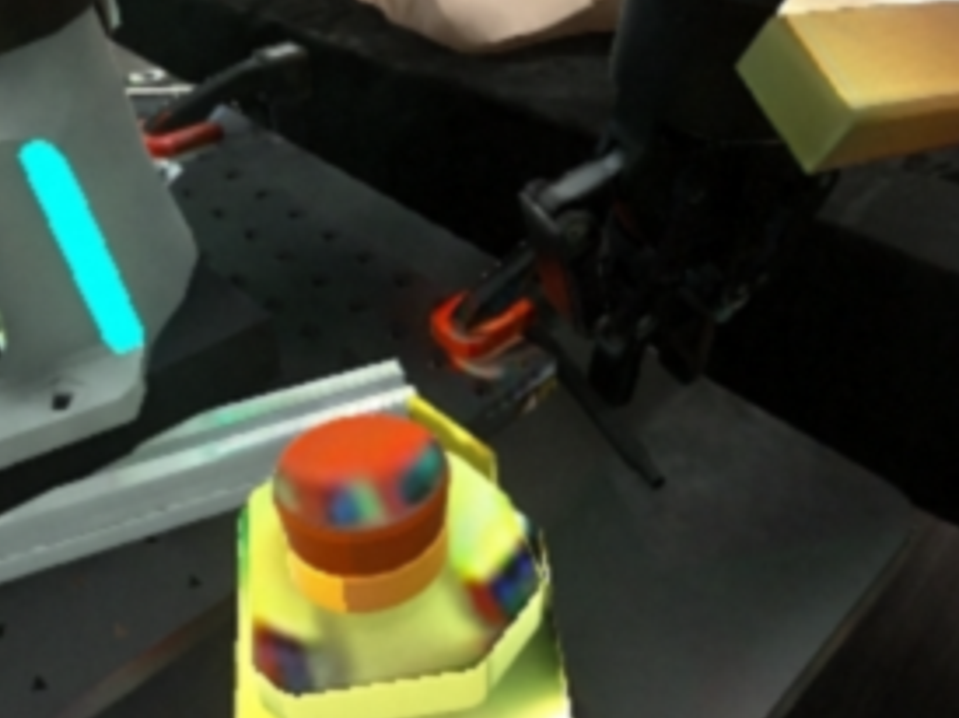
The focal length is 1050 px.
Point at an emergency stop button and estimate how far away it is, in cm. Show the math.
Location: (425, 646)
Edge pixels: (238, 691), (559, 640)
Apparent size = √((559 − 238)² + (691 − 640)²) = 325 px
Physical size ≈ 7.9 cm
Distance from the camera = focal length × physical size / apparent size = 1050 × 7.9 / 325 = 25.5 cm
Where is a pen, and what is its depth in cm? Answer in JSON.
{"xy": [628, 439], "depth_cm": 40.5}
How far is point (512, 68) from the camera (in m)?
0.59
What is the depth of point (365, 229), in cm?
52.5
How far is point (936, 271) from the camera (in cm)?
46.8
